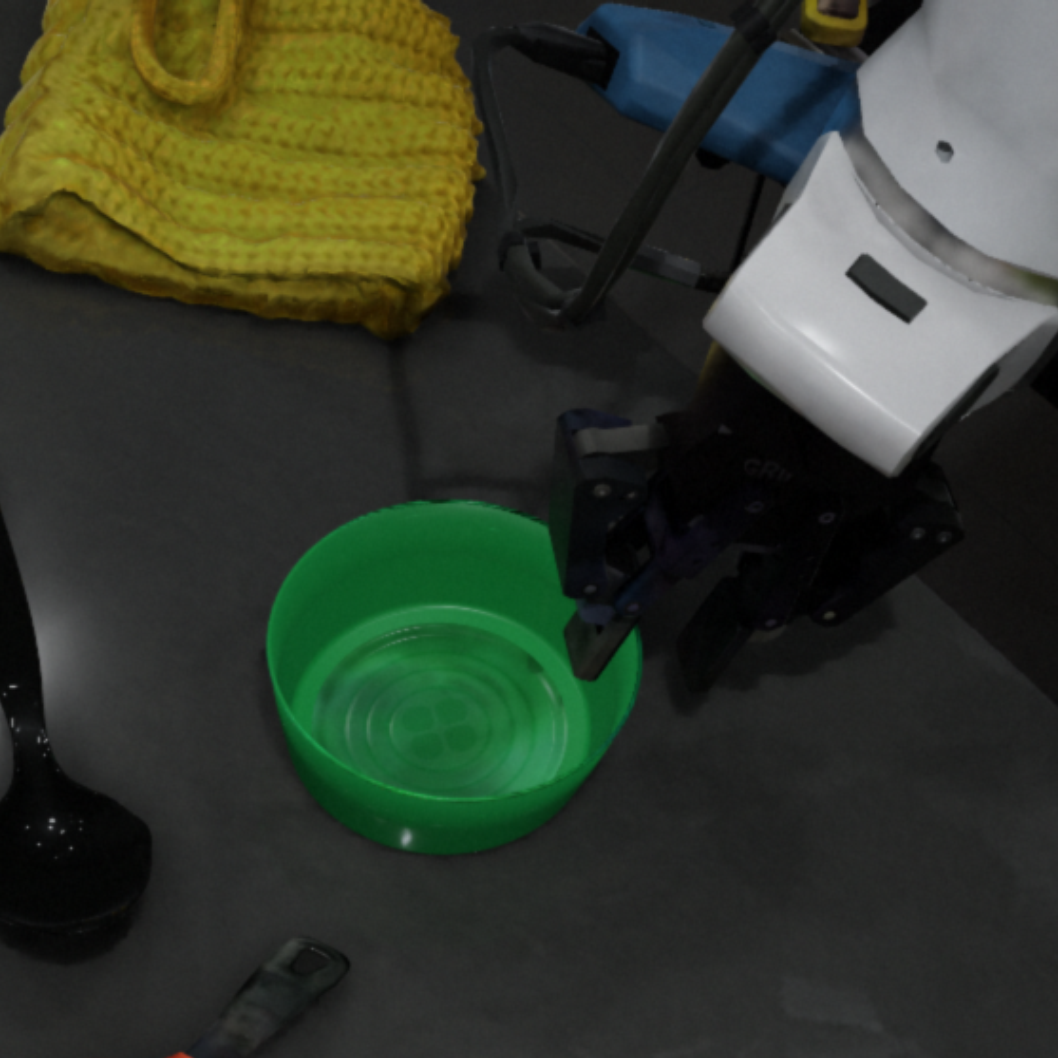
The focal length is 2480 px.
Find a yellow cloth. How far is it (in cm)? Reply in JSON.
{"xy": [152, 177], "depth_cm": 91.5}
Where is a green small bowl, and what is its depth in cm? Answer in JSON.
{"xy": [416, 684], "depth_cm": 83.2}
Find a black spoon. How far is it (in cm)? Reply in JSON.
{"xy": [35, 870], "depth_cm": 76.8}
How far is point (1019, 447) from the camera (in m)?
2.202
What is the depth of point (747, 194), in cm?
232.4
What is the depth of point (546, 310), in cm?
59.5
